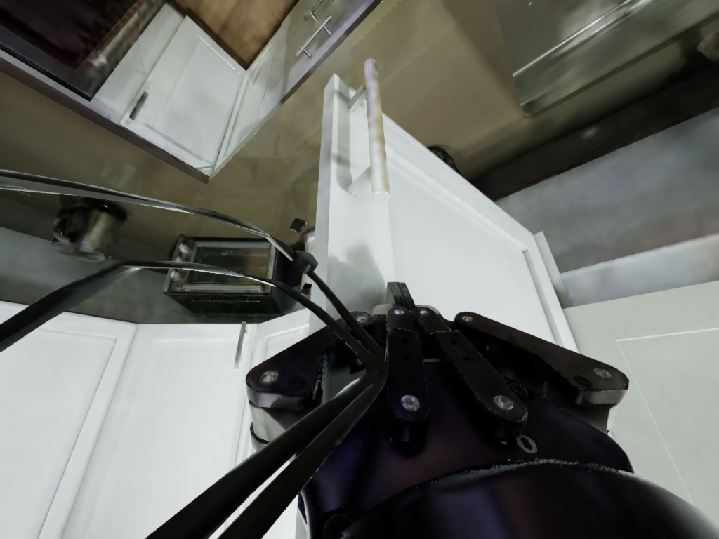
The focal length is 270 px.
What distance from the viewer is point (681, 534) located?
1.23 inches

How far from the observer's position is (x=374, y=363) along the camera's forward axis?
0.250 feet

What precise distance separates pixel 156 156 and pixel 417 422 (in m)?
1.103

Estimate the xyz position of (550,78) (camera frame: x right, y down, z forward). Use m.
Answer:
(0.562, -0.562, 0.779)

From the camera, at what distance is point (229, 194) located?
1.000m

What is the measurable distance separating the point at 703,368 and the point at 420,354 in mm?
481

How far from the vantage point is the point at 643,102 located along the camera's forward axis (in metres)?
0.713

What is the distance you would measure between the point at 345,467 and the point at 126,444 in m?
1.118

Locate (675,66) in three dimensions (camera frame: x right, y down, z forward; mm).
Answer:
(775, -499, 651)

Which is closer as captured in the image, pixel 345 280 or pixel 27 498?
pixel 345 280

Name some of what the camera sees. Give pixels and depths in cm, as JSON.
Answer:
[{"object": "shiny container", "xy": [97, 224], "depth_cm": 96.1}]

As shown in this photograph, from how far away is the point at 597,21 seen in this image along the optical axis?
2.433 feet

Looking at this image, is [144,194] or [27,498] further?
[144,194]

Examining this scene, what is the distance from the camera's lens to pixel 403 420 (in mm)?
66

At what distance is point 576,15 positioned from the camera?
731 millimetres

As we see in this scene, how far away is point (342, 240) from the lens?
17.4 cm

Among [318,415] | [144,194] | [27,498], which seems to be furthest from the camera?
[144,194]

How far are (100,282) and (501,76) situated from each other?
2.880 feet
